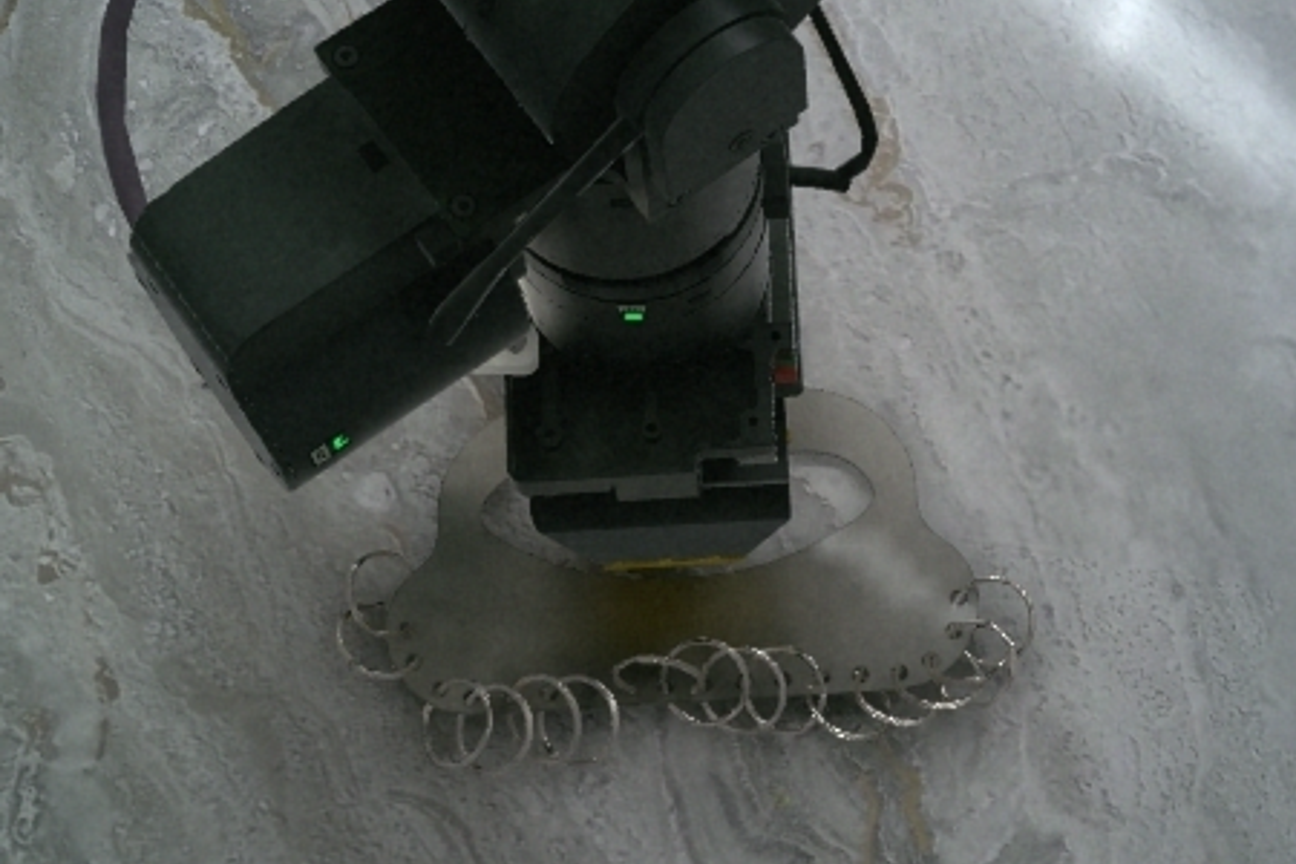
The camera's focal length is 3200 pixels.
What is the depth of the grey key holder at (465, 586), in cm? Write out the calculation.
Physical size ≈ 15.2 cm
Opposite edges: (348, 609), (958, 551)
Size in pixels = √((958 - 348)² + (609 - 551)²) = 613 px
Depth = focal length × physical size / size in pixels = 3200 × 15.2 / 613 = 79.3 cm
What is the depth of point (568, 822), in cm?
78.0
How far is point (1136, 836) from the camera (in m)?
0.774
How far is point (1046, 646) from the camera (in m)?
0.792
